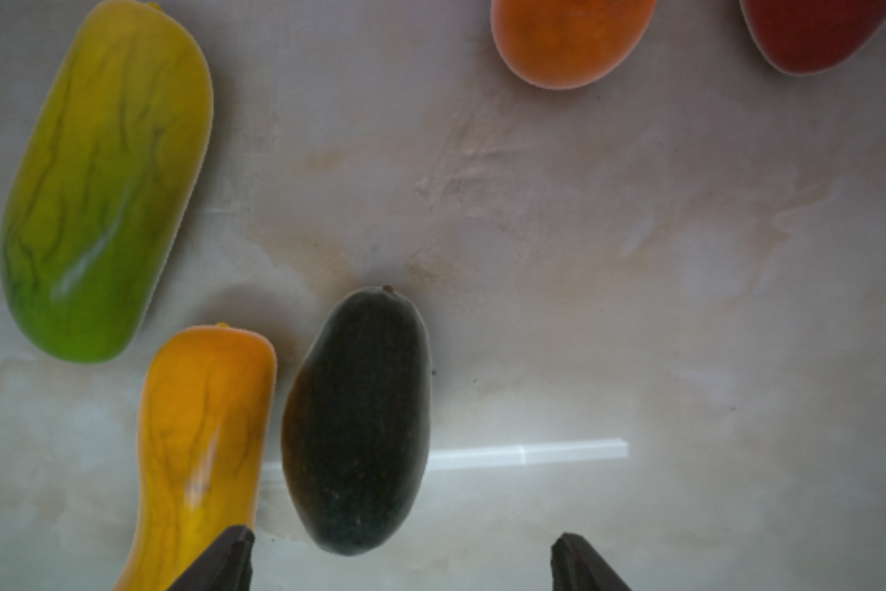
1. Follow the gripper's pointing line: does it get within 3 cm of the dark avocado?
Yes.
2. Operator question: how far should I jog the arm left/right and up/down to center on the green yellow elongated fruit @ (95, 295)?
Needs 10.0 cm left and 2.5 cm up to point at the green yellow elongated fruit @ (95, 295).
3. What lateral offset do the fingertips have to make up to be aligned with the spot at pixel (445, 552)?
From here, 1.9 cm right.
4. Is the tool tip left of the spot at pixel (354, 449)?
No.
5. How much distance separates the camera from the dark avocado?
The dark avocado sits about 13.2 cm away.
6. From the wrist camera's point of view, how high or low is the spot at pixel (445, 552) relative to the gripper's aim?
Estimate: 8.4 cm down.
